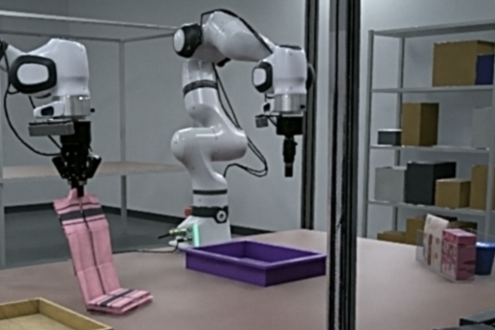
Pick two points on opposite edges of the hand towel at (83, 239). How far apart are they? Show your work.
Physical span ≈ 31.1 cm
Endpoints: (60, 198), (125, 314)
Apparent span = √((125 − 60)² + (314 − 198)²) = 133 px
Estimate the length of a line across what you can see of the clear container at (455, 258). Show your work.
Physical span ≈ 10.3 cm
Endpoints: (451, 280), (459, 245)
Apparent span = √((459 − 451)² + (280 − 245)²) = 36 px
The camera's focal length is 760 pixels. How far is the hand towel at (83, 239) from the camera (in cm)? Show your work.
Depth = focal length × physical span / apparent span = 760 × 31.1 / 133 = 177.7 cm
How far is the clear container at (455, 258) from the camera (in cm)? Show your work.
Depth = focal length × physical span / apparent span = 760 × 10.3 / 36 = 217.4 cm
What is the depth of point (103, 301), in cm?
175.0
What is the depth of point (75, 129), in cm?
175.6
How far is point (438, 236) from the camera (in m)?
2.220
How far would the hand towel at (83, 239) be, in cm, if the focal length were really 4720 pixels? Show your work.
Depth = focal length × physical span / apparent span = 4720 × 31.1 / 133 = 1103.7 cm
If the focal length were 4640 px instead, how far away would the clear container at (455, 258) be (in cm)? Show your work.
Depth = focal length × physical span / apparent span = 4640 × 10.3 / 36 = 1327.6 cm
